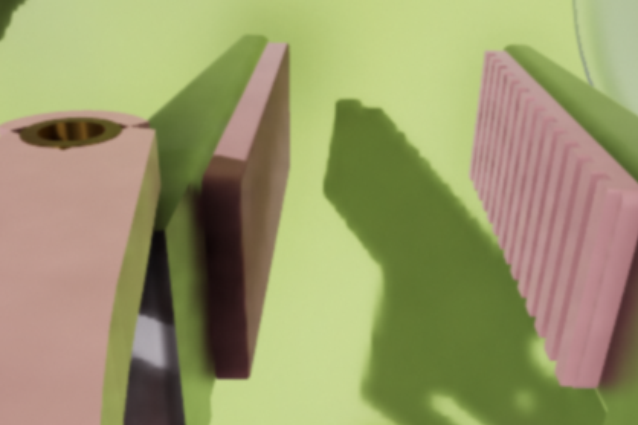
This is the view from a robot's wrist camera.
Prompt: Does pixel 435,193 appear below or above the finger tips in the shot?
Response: below

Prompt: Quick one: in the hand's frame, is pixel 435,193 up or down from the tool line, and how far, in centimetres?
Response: 2.2 centimetres down

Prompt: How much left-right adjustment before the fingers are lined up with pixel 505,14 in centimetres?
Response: 2.4 centimetres to the right

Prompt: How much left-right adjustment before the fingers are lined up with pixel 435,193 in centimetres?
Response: 1.2 centimetres to the right

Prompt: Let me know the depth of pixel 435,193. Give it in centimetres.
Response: 13.7 centimetres

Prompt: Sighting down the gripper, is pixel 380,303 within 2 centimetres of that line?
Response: nope

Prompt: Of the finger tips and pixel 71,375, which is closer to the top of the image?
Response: the finger tips

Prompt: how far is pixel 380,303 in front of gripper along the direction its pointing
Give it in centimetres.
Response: 1.8 centimetres

